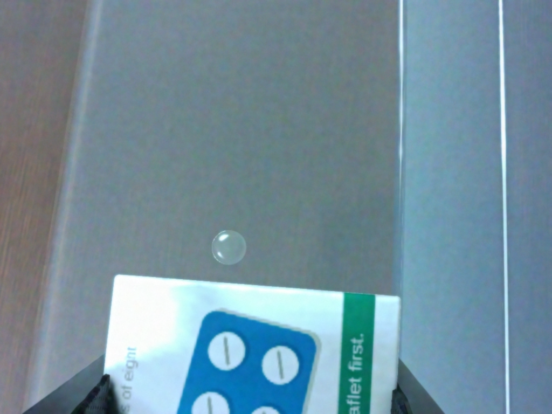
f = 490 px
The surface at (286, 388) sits 0.082 m from the camera.
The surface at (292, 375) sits 0.083 m from the camera.
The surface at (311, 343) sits 0.084 m from the camera.
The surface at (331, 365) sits 0.084 m from the camera.
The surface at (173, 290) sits 0.086 m from the camera.
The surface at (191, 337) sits 0.084 m from the camera.
